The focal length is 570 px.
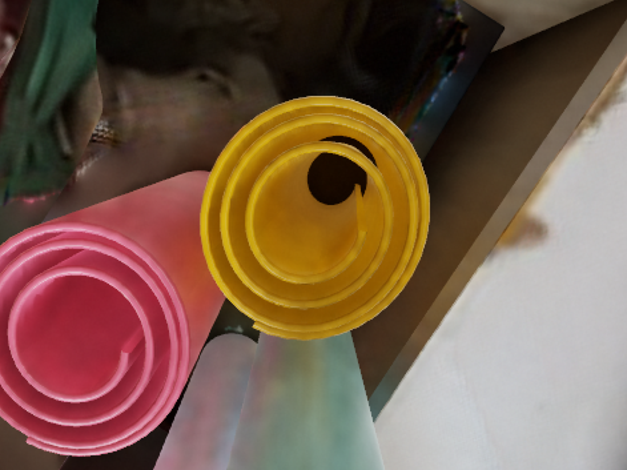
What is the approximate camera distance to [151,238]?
0.495ft

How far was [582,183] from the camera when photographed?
0.223 metres

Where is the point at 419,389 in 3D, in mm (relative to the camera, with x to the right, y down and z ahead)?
(43, 63, 231)

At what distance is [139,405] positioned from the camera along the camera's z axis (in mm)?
162

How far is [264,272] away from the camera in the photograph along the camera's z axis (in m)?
0.165

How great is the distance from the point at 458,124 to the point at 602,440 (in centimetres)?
23.5

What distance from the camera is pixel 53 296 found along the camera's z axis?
0.536 feet

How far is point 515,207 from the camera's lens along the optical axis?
22.6 centimetres

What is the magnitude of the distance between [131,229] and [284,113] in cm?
5.0

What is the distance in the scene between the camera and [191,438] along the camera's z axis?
8.58 inches

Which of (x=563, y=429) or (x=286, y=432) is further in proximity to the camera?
(x=563, y=429)

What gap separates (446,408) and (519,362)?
3.4cm

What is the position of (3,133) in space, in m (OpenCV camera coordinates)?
(-0.131, -0.043, 0.233)

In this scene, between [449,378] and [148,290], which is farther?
[449,378]

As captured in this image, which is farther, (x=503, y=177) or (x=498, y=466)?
(x=503, y=177)

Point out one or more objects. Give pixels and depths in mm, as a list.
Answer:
- pink paper roll [65, 329]: 170 mm
- yellow paper roll [265, 221]: 168 mm

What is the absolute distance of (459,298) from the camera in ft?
0.743

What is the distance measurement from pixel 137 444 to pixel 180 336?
19.7 cm
